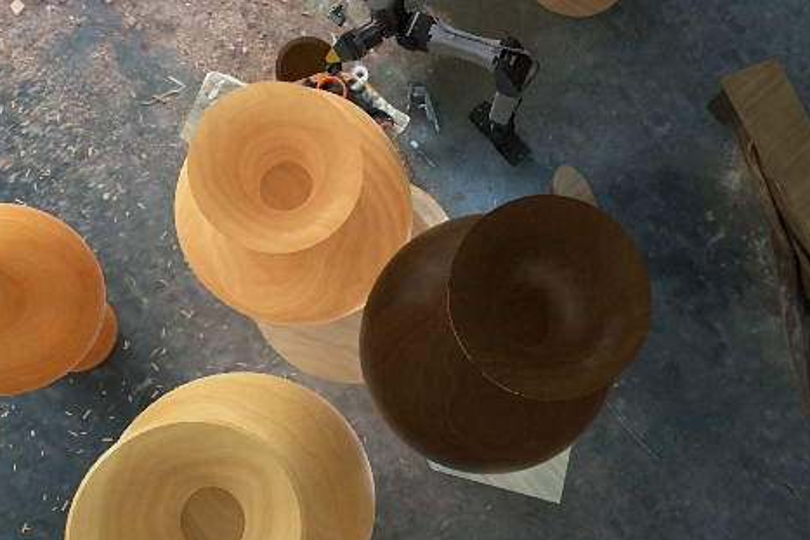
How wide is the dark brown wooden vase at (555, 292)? My estimate is 0.49 meters.
